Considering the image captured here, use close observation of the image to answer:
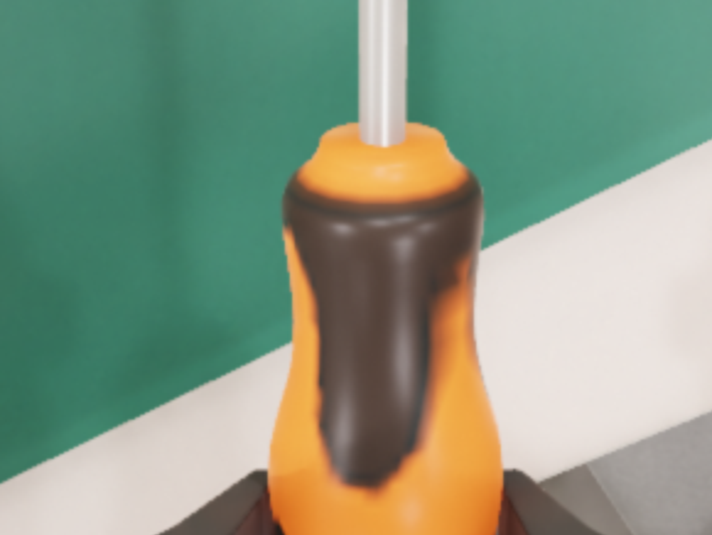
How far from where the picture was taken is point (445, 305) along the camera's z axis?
15.7cm

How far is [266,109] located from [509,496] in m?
0.09

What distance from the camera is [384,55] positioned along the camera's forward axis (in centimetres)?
15.2

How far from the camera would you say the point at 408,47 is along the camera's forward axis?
22.9 centimetres

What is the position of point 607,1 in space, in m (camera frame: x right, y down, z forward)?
(0.039, -0.041, 0.225)

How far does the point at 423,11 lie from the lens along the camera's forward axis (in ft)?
0.74

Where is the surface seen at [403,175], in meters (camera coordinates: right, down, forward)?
(0.005, -0.010, 0.152)

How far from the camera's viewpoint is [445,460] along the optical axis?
0.528 feet

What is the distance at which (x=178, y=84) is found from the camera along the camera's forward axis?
23.3 cm

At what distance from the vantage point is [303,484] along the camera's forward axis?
0.16m

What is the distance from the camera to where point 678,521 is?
3.058ft

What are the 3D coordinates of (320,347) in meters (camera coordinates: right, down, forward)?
(-0.004, 0.009, 0.160)

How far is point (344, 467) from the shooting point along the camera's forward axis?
0.526ft
